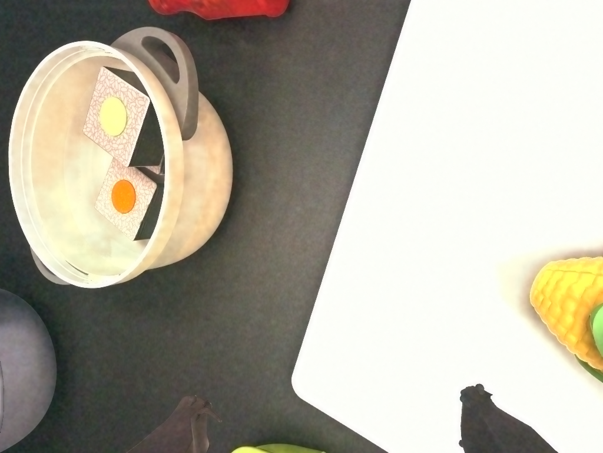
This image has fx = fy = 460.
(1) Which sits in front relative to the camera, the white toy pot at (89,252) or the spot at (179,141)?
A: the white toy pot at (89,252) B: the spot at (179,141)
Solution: B
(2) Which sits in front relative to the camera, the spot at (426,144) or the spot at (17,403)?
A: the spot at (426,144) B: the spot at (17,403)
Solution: A
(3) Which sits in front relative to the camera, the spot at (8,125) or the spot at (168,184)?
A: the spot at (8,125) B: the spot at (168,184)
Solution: B
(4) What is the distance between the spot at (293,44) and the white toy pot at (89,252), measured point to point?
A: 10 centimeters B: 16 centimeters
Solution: B
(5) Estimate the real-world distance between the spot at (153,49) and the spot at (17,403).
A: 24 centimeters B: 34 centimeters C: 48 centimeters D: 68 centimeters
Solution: A
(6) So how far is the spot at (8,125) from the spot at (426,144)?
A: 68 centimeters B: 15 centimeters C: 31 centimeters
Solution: C
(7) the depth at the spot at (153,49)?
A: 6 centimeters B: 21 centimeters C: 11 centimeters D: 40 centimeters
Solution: B
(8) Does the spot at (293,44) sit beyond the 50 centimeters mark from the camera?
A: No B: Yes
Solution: A
